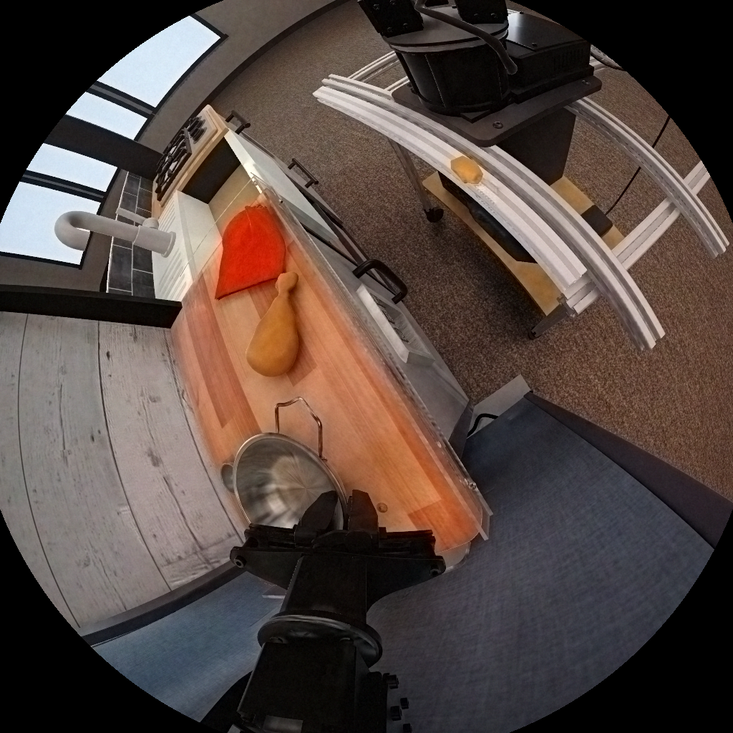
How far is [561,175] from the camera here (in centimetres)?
38.2

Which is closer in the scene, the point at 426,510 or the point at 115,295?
the point at 426,510

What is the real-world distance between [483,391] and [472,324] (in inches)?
6.86

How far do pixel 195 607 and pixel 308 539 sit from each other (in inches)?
23.13

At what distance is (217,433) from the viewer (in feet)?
0.891

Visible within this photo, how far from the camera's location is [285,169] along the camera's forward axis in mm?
648

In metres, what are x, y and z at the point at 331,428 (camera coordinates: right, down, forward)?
(-0.028, 0.048, 0.206)

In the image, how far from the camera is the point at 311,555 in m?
0.093

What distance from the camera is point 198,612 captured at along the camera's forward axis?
290 mm

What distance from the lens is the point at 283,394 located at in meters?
0.227

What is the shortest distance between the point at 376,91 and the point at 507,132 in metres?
0.174

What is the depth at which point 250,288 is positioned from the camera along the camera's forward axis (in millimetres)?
251

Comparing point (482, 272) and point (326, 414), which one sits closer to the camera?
point (326, 414)

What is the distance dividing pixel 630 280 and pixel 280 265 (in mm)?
281

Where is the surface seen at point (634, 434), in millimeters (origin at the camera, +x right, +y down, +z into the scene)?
(708, 179, 449)

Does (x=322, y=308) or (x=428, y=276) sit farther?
(x=428, y=276)

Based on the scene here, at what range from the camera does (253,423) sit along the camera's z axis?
9.61 inches
